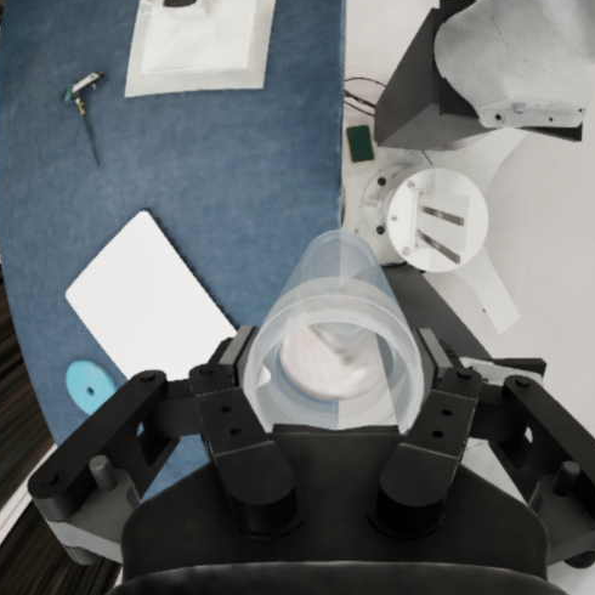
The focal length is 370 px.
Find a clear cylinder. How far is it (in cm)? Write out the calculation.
Location: (332, 282)
Edge pixels: (259, 330), (411, 331)
Size in the image = √((411 - 259)² + (331 - 330)²) = 152 px
Real size ≈ 5.1 cm
Depth = focal length · real size / size in the image = 370 · 5.1 / 152 = 12.4 cm
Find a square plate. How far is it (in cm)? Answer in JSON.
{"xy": [211, 12], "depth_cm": 31.5}
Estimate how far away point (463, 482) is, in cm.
6.9
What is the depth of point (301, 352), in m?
0.189
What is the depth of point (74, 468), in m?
0.063
